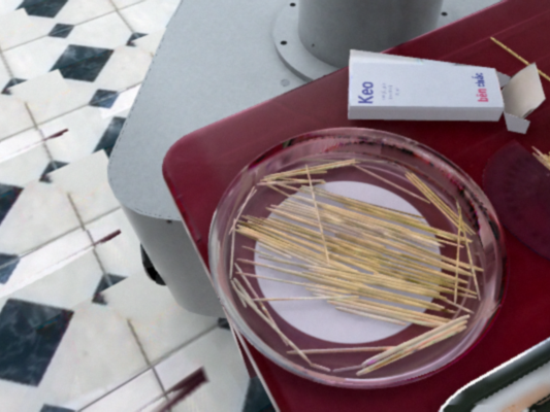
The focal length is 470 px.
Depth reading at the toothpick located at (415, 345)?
0.221 m
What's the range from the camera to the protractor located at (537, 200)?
0.268 m
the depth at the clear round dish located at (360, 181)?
0.282 m
